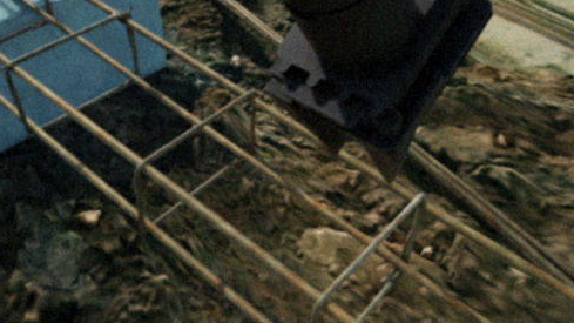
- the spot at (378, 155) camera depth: 32 cm
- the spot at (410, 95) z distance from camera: 31 cm
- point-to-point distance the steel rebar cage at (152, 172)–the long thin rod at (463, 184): 50 cm
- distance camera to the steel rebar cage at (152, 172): 46 cm
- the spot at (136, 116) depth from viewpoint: 96 cm
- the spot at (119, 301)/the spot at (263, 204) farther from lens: The spot at (263, 204)
